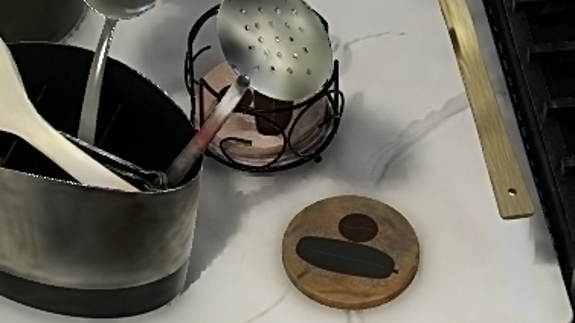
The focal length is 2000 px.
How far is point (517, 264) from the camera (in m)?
1.450
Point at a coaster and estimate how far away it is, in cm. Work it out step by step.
Position in the image: (357, 262)
Opposite edges: (282, 252), (419, 252)
Size in pixels = 419 - 282 = 137 px
Real size ≈ 9.9 cm
Distance = focal length * real size / size in pixels = 2000 * 9.9 / 137 = 144.5 cm
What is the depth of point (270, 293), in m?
1.429
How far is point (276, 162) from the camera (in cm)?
149.4
